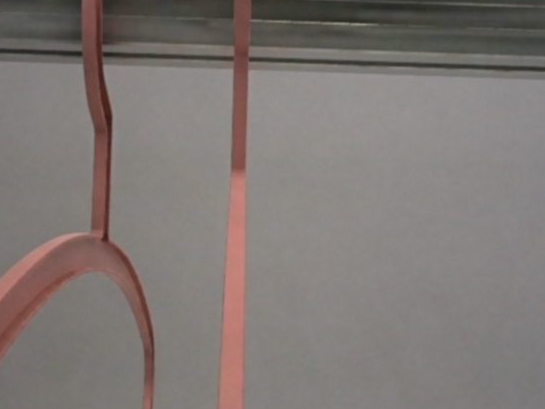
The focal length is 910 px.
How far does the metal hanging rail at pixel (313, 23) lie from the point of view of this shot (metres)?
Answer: 0.337
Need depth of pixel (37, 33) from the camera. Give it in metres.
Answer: 0.333
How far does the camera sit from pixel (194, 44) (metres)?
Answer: 0.334
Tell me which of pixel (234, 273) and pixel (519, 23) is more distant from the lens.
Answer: pixel (519, 23)
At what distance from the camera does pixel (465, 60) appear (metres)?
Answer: 0.343
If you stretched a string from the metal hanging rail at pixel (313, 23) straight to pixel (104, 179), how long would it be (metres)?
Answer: 0.096
